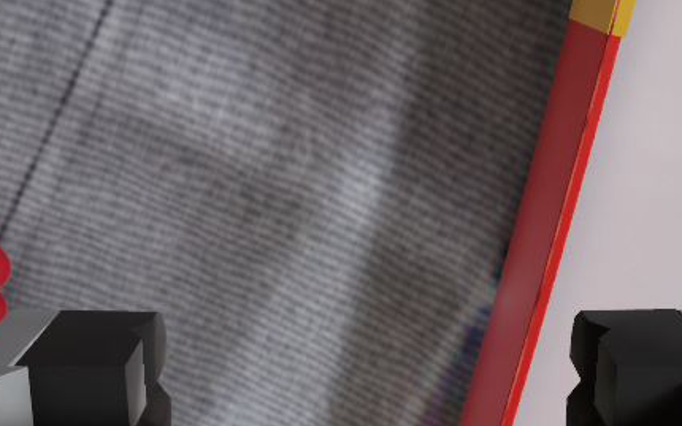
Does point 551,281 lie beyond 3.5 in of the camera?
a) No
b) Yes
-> b) Yes
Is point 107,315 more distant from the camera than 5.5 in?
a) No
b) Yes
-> a) No
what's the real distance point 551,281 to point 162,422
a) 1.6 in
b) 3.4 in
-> b) 3.4 in
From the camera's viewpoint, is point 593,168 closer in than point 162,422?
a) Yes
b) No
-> b) No
